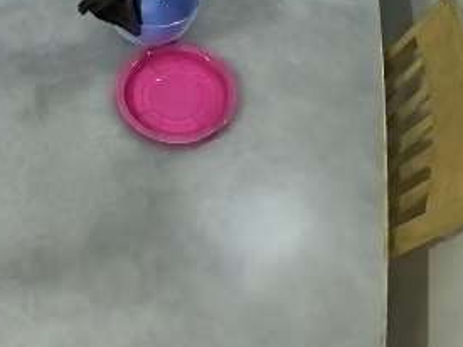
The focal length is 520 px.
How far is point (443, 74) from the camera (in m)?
0.802
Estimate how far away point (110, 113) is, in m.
0.739
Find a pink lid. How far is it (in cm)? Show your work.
Location: (202, 90)
Edge pixels: (116, 93), (235, 93)
Size in pixels = 235 - 116 = 119 px
Actual size ~ 17.7 cm
Distance from the camera = focal length * actual size / size in pixels = 520 * 17.7 / 119 = 77.3 cm
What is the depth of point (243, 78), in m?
0.822
